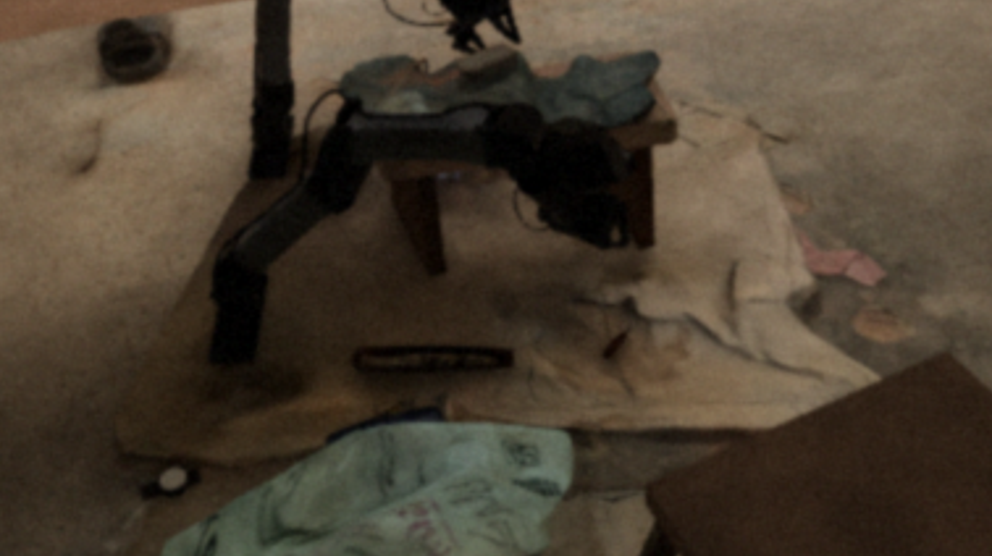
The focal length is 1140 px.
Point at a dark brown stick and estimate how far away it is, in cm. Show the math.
Location: (426, 360)
Edge pixels: (352, 359), (514, 359)
Apparent size = 514 - 352 = 162 px
Actual size ≈ 22.8 cm
Depth = focal length · actual size / apparent size = 1140 · 22.8 / 162 = 160.4 cm
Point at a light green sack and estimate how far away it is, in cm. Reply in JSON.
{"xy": [345, 538], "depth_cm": 125.2}
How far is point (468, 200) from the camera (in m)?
1.939
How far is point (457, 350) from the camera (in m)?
1.605
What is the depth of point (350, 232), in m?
1.903
